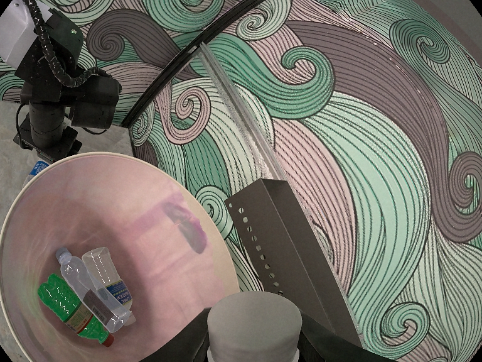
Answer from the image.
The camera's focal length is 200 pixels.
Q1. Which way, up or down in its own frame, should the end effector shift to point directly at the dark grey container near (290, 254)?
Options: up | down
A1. down

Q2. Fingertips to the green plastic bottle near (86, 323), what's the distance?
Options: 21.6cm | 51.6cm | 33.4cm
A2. 33.4cm

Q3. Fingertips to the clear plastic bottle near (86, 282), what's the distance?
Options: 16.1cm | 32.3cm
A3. 32.3cm

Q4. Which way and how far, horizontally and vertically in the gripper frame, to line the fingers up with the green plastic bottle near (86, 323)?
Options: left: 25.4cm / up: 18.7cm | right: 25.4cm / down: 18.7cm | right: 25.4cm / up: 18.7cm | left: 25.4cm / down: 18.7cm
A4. left: 25.4cm / down: 18.7cm

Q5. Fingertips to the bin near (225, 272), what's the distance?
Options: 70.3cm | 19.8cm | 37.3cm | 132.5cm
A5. 19.8cm

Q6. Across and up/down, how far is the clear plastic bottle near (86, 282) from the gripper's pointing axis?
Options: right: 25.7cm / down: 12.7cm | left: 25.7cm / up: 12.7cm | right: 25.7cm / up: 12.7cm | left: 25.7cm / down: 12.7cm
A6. left: 25.7cm / down: 12.7cm

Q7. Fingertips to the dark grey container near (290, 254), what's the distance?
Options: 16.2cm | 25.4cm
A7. 16.2cm

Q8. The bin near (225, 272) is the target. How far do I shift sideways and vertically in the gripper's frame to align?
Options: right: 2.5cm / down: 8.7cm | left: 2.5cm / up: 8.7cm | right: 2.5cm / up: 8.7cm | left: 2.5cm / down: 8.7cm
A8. left: 2.5cm / down: 8.7cm

